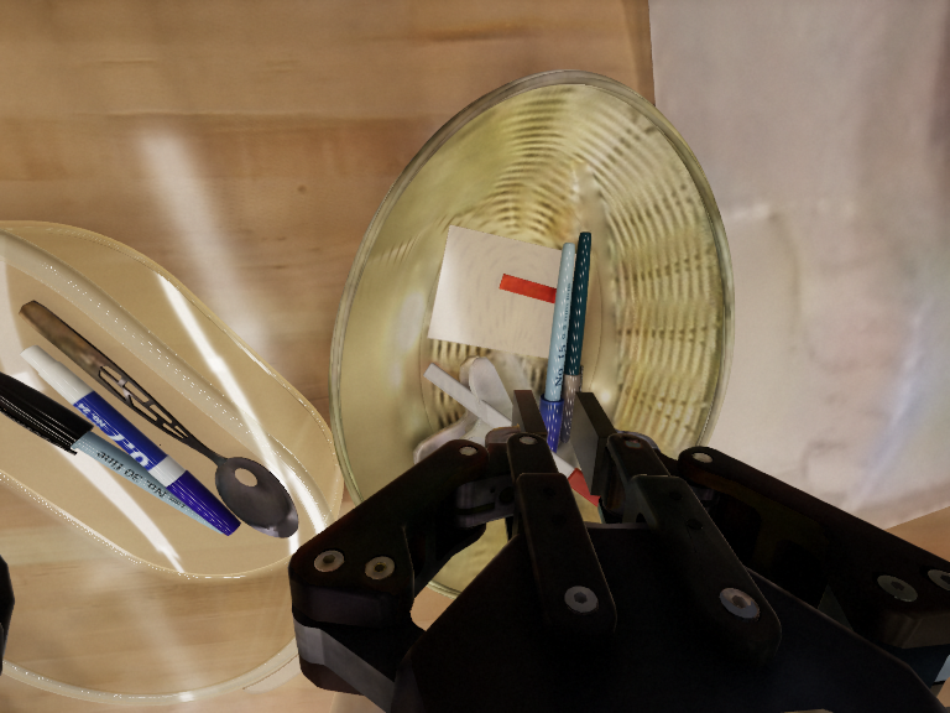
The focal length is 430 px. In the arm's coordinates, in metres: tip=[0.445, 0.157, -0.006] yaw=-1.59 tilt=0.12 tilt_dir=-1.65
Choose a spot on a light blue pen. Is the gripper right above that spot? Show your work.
Light blue pen: pixel (552, 410)
Where the gripper would land: (514, 355)
Gap right in the picture ≈ 0.020 m
Gap up in the picture ≈ -0.029 m
Picture right, in the arm's axes = (cos(yaw), sin(yaw)) = (cos(-1.59), sin(-1.59)) = (-0.019, -1.000)
Picture up, in the arm's axes = (-sin(yaw), cos(yaw)) = (1.000, -0.019)
Move = gap right × picture right + gap up × picture up = 0.020 × (-0.019, -1.000) + (-0.029) × (1.000, -0.019) = (-0.029, -0.019) m
New position = tip + move = (0.445, 0.157) + (-0.029, -0.019) = (0.416, 0.138) m
Length of the move = √((-0.029)² + (-0.019)²) = 0.035 m
Lined up (within 0.02 m)? 0.035 ≥ 0.02, so no
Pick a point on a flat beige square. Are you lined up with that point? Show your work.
Flat beige square: pixel (513, 287)
Where the gripper would land: (514, 355)
Gap right in the picture ≈ -0.004 m
Gap up in the picture ≈ 0.037 m
Picture right, in the arm's axes = (cos(yaw), sin(yaw)) = (cos(-1.59), sin(-1.59)) = (-0.019, -1.000)
Picture up, in the arm's axes = (-sin(yaw), cos(yaw)) = (1.000, -0.019)
Move = gap right × picture right + gap up × picture up = -0.004 × (-0.019, -1.000) + 0.037 × (1.000, -0.019) = (0.037, 0.003) m
New position = tip + move = (0.445, 0.157) + (0.037, 0.003) = (0.482, 0.160) m
Length of the move = √(0.037² + 0.003²) = 0.037 m
Lined up (within 0.02 m)? 0.037 ≥ 0.02, so no
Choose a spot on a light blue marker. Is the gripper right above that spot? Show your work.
Light blue marker: pixel (113, 461)
Where the gripper would land: (514, 355)
Gap right in the picture ≈ -0.212 m
Gap up in the picture ≈ -0.055 m
Picture right, in the arm's axes = (cos(yaw), sin(yaw)) = (cos(-1.59), sin(-1.59)) = (-0.019, -1.000)
Picture up, in the arm's axes = (-sin(yaw), cos(yaw)) = (1.000, -0.019)
Move = gap right × picture right + gap up × picture up = -0.212 × (-0.019, -1.000) + (-0.055) × (1.000, -0.019) = (-0.051, 0.213) m
New position = tip + move = (0.445, 0.157) + (-0.051, 0.213) = (0.394, 0.370) m
Length of the move = √((-0.051)² + 0.213²) = 0.219 m
Lined up (within 0.02 m)? 0.219 ≥ 0.02, so no
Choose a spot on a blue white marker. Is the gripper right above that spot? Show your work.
Blue white marker: pixel (176, 477)
Where the gripper would land: (514, 355)
Gap right in the picture ≈ -0.184 m
Gap up in the picture ≈ -0.067 m
Picture right, in the arm's axes = (cos(yaw), sin(yaw)) = (cos(-1.59), sin(-1.59)) = (-0.019, -1.000)
Picture up, in the arm's axes = (-sin(yaw), cos(yaw)) = (1.000, -0.019)
Move = gap right × picture right + gap up × picture up = -0.184 × (-0.019, -1.000) + (-0.067) × (1.000, -0.019) = (-0.064, 0.185) m
New position = tip + move = (0.445, 0.157) + (-0.064, 0.185) = (0.381, 0.342) m
Length of the move = √((-0.064)² + 0.185²) = 0.196 m
Lined up (within 0.02 m)? 0.196 ≥ 0.02, so no
